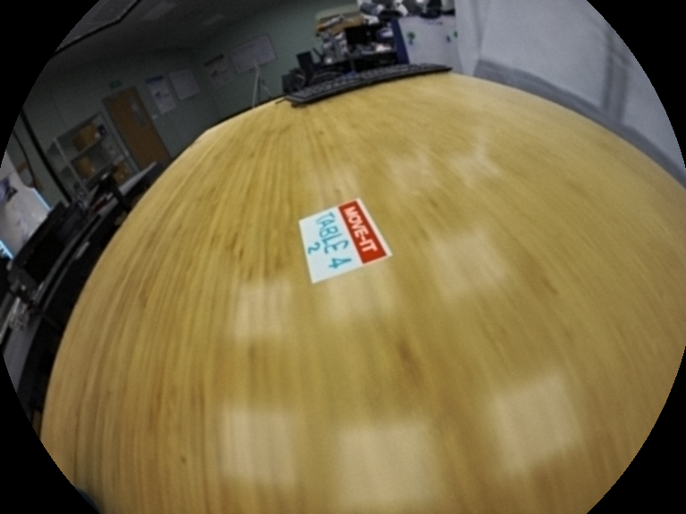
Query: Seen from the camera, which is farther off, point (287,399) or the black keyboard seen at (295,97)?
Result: The black keyboard seen at (295,97)
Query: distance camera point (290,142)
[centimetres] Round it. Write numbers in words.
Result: Twenty-six centimetres
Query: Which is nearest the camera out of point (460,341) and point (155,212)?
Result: Point (460,341)
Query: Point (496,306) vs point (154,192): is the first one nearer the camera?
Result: Yes
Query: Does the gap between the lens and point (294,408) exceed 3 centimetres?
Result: Yes
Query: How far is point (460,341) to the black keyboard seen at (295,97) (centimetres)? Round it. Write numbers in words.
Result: Fifty-five centimetres
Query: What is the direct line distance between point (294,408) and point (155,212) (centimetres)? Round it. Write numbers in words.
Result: Thirty-one centimetres
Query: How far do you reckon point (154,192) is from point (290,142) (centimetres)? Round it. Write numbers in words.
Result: Twenty-nine centimetres
